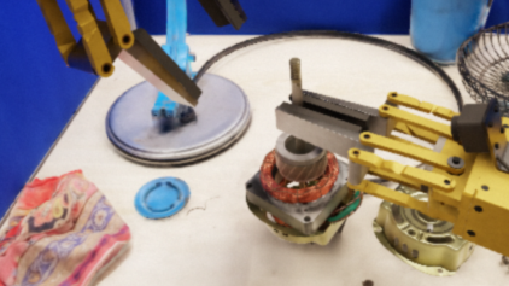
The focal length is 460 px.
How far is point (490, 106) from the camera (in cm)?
28.0
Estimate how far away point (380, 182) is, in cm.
50.4
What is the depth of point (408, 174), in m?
0.29
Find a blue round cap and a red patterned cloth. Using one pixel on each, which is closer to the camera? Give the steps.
Blue round cap: at (169, 202), depth ≈ 50.2 cm
Red patterned cloth: at (64, 238), depth ≈ 44.5 cm
Depths: 44.5 < 50.2
Closer: red patterned cloth
